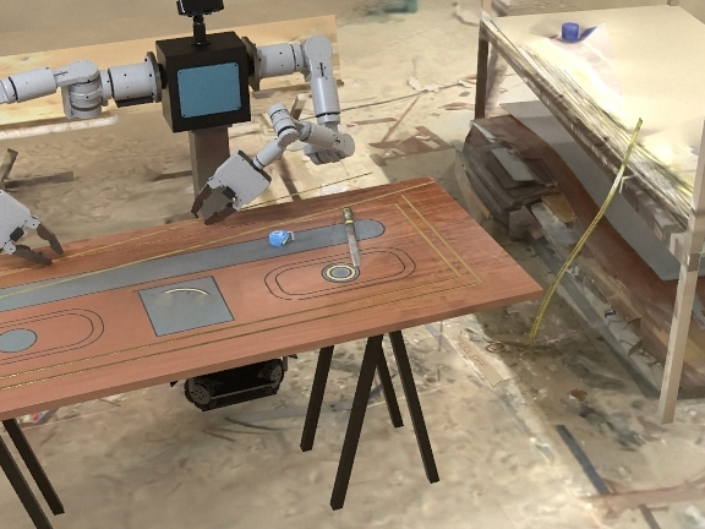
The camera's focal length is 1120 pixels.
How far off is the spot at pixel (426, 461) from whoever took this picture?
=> 4.03 m or so.
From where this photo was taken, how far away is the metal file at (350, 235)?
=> The metal file at (350, 235) sits about 3.80 m away.
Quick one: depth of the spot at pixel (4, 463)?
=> Estimated at 3.39 m.
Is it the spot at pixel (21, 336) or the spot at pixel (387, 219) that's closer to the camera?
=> It looks like the spot at pixel (21, 336) is nearer.
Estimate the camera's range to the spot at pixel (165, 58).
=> Maybe 3.79 m.
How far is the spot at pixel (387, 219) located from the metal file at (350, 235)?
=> 0.18 m
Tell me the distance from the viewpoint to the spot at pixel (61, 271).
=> About 3.65 m.
